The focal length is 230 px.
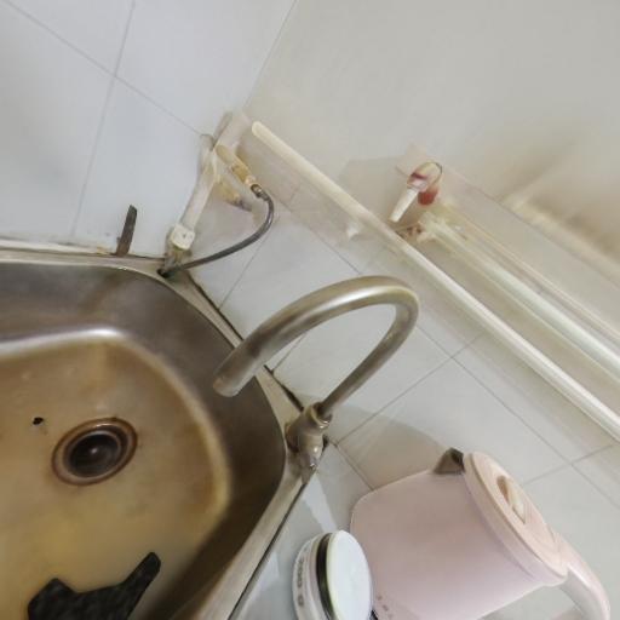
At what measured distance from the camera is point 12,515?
0.306 m

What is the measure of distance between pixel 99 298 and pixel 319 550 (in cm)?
59.4

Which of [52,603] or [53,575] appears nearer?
[52,603]

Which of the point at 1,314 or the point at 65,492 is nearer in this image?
the point at 65,492

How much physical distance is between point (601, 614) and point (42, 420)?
2.555 feet

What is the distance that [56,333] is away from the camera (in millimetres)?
469

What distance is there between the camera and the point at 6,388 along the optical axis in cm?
38.8

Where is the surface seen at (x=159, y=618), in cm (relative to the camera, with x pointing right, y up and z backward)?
(-18.4, -37.5, -27.8)

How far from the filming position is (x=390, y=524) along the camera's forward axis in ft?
1.026

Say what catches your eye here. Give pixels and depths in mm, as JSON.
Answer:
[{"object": "hose", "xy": [268, 222], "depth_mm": 409}, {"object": "metallic faucet spout", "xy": [287, 326], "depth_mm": 150}, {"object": "tap lever", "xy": [310, 461], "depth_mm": 362}, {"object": "small jar", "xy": [303, 602], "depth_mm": 243}]

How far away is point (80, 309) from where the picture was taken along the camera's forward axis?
477mm

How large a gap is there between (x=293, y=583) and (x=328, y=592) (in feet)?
0.189

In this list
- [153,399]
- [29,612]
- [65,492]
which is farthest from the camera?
[153,399]

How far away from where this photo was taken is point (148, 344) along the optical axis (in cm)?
57.5

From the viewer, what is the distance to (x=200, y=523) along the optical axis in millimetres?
405

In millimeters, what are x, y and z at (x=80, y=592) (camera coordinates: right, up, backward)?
(-292, -360, -291)

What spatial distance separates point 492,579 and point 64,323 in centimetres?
78.3

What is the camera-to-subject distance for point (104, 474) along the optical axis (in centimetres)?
39.0
